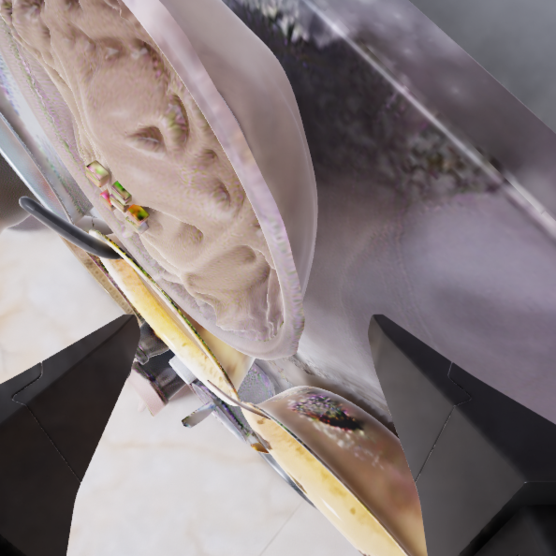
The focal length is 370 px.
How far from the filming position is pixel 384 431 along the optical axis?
0.284m

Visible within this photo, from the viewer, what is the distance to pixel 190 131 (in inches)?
4.76

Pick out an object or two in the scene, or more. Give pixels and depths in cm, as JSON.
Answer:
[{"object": "vegetable cube", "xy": [96, 177], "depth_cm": 15.1}, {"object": "small grey spoon", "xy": [202, 415], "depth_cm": 41.4}, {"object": "black handled ladle", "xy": [69, 232], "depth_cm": 27.3}]

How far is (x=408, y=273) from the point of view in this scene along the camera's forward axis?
174 millimetres

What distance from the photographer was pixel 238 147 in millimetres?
82

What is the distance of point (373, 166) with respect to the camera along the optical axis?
0.492ft

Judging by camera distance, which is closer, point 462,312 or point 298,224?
point 298,224

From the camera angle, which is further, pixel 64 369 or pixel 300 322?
pixel 300 322

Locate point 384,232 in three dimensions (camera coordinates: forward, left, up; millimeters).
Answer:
(169, -49, 21)

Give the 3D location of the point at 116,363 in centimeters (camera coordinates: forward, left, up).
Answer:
(11.7, 5.2, -2.8)

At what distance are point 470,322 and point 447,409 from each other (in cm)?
9.4

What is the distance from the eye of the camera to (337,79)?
5.40 inches

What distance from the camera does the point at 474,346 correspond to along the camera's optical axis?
172 mm

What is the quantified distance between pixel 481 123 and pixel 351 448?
0.225 metres

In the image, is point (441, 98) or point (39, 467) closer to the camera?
point (39, 467)

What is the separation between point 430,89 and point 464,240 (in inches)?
2.17

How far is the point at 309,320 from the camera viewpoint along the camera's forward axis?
0.285 metres

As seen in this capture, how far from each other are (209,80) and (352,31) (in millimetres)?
74
